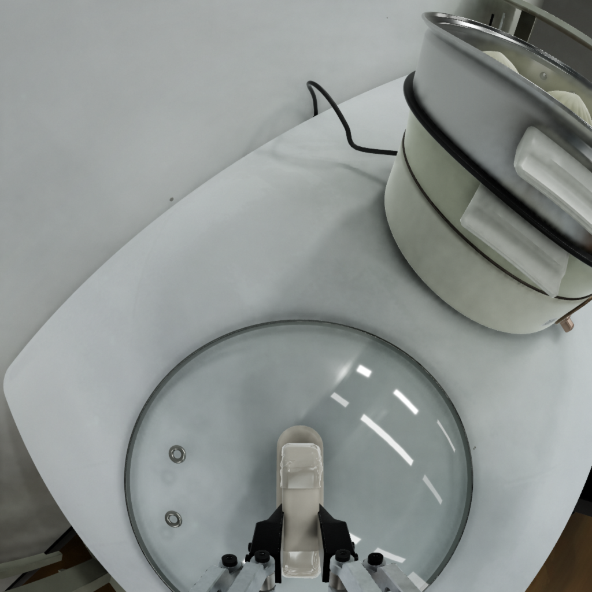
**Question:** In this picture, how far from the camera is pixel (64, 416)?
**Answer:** 21.8 centimetres, roughly.

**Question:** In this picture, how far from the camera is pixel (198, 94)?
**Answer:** 26.6 centimetres, roughly.

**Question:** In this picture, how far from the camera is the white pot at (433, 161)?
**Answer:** 19.4 centimetres, roughly.

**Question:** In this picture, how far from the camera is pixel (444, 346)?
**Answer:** 25.3 centimetres, roughly.

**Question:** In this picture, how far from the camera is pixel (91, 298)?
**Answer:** 27.6 centimetres, roughly.

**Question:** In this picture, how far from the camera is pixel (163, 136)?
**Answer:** 27.1 centimetres, roughly.

